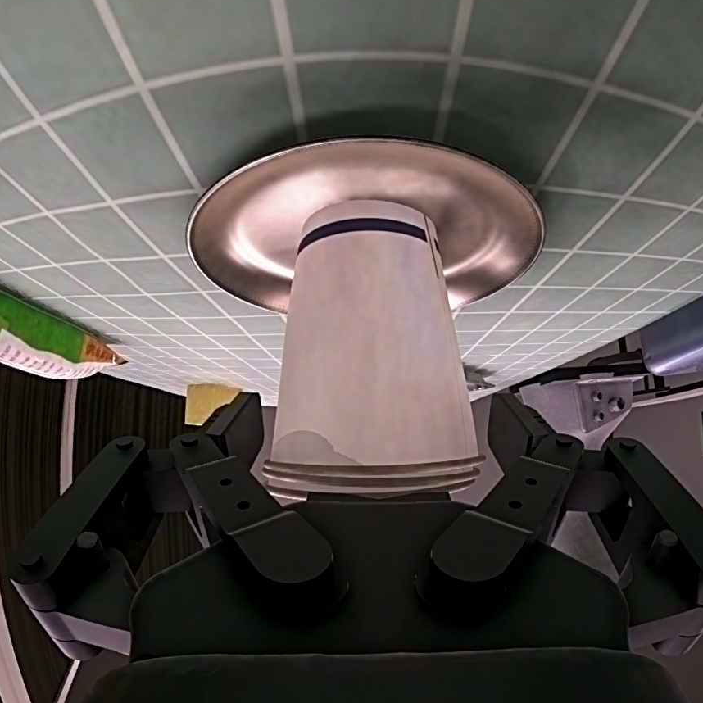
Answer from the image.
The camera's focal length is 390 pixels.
- Estimate the distance from the camera to the silver metal saucer @ (x=227, y=242).
A: 57mm B: 92mm C: 148mm D: 239mm
- C
- Estimate depth: the white paper cup @ (x=354, y=335).
A: 156mm B: 110mm
- B
- The spot at pixel (x=599, y=301) vs the spot at pixel (x=530, y=377), which is nearer the lens?
A: the spot at pixel (x=530, y=377) B: the spot at pixel (x=599, y=301)
- B
- distance from the white paper cup @ (x=354, y=335) to the silver metal saucer @ (x=227, y=242)?
A: 75mm B: 38mm
- A
- The spot at pixel (x=171, y=103) and the spot at pixel (x=599, y=301): distance?
A: 903mm B: 488mm C: 264mm
- C
- Find the distance between the spot at pixel (x=171, y=103) and the camera.
A: 80mm B: 132mm
- A
- Am I right that the spot at pixel (x=666, y=310) is closer to the camera than the spot at pixel (x=118, y=186), or not?
A: No B: Yes
- A
